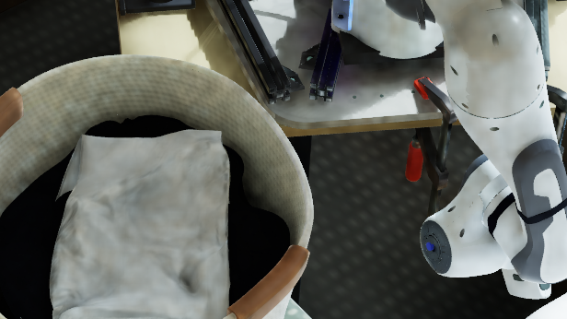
How much more distant than the spot at (151,138) is the spot at (28,42)? A rough figure will do. Tell me briefly. Answer: About 147 centimetres.
So how far away from us is the spot at (259,16) in this picture? A rough figure will do. Tell me briefly. Answer: Maybe 245 centimetres.
depth of the spot at (517,218)
A rough figure will do. Tell me briefly. Answer: About 208 centimetres.
